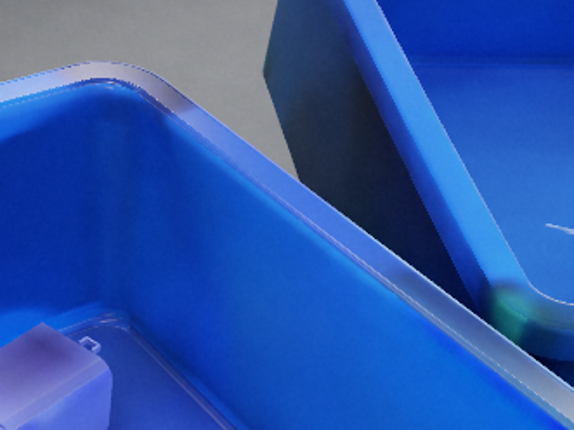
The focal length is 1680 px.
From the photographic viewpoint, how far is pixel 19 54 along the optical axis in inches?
81.27

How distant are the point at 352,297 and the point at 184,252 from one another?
7.3 cm

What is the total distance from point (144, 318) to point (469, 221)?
121 millimetres

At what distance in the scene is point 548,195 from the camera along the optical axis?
1.943 feet

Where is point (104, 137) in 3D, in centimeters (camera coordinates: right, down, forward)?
(-5.1, -2.2, 47.1)

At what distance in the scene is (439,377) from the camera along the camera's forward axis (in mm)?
390

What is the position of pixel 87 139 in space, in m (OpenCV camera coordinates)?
(-0.055, -0.021, 0.469)

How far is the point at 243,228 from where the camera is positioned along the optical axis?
438mm

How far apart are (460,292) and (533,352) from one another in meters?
0.05

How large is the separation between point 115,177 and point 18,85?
0.04 m

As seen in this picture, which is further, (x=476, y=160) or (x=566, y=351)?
(x=476, y=160)

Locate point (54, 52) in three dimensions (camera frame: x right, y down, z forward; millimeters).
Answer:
(-286, -199, 2078)

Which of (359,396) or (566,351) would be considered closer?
(566,351)

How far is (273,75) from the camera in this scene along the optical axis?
62.1cm

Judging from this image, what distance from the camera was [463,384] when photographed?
0.38 m

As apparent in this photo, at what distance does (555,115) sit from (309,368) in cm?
24.1

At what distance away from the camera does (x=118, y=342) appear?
49.5cm

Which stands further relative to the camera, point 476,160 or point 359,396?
point 476,160

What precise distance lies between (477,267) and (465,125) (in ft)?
0.75

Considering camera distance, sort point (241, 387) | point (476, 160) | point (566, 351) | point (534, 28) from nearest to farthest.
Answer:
point (566, 351), point (241, 387), point (476, 160), point (534, 28)

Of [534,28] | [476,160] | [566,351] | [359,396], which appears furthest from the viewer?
[534,28]

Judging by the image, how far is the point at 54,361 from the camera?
44.2cm

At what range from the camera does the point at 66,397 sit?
434 millimetres
